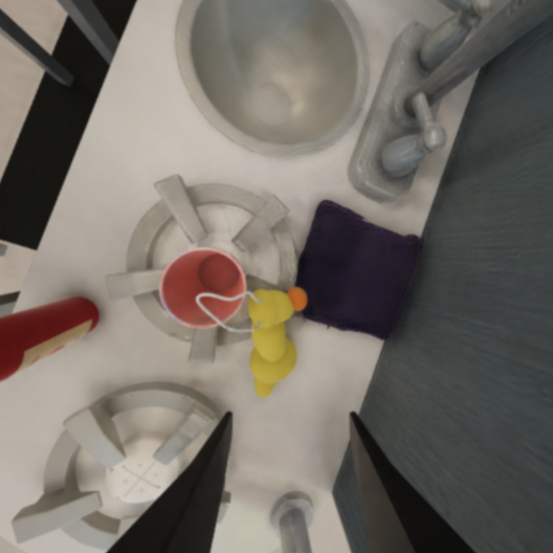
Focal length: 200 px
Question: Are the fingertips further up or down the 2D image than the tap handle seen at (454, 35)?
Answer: In the 2D image, the fingertips appear further down.

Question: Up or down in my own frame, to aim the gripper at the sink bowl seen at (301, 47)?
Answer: Move up.

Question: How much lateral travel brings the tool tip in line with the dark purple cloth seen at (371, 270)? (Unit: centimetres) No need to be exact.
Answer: Approximately 7 centimetres to the right.

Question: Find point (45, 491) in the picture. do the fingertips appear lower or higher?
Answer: In the picture, the fingertips appear higher than point (45, 491).

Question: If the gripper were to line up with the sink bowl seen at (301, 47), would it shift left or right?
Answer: From what I can see, right.

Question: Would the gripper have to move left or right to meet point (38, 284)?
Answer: Going by the photo, left.

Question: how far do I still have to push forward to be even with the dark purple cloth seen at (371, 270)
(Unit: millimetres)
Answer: 82 millimetres along the approach axis.

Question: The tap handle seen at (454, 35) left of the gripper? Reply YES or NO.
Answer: NO

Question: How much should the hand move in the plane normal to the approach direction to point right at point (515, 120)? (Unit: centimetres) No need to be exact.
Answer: Move 18 centimetres to the right and 19 centimetres up.

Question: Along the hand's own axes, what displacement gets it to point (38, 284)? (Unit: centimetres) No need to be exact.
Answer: In the gripper's frame, the offset from the fingertips to point (38, 284) is 18 centimetres to the left, 6 centimetres up and 4 centimetres forward.

